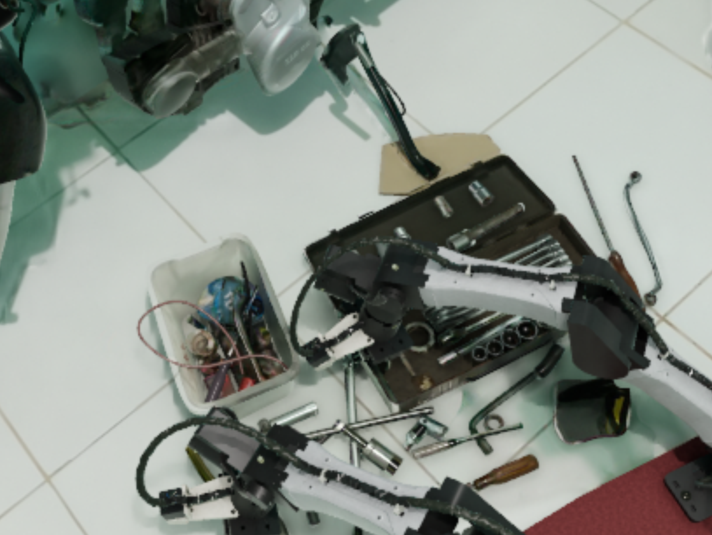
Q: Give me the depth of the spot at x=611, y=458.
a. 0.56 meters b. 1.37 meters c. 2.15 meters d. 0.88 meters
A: b. 1.37 meters
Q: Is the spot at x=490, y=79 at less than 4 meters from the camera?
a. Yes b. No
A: a. Yes
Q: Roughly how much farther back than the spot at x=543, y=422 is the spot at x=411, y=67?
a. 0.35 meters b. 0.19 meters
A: a. 0.35 meters
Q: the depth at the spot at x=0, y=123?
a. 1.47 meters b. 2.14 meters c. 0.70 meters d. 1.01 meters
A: d. 1.01 meters
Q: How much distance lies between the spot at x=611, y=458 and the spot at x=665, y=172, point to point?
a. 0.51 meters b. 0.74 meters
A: a. 0.51 meters
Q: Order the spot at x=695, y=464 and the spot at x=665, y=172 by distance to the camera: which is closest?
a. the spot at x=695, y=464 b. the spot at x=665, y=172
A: a. the spot at x=695, y=464
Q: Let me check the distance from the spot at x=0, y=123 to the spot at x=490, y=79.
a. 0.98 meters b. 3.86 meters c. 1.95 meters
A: a. 0.98 meters
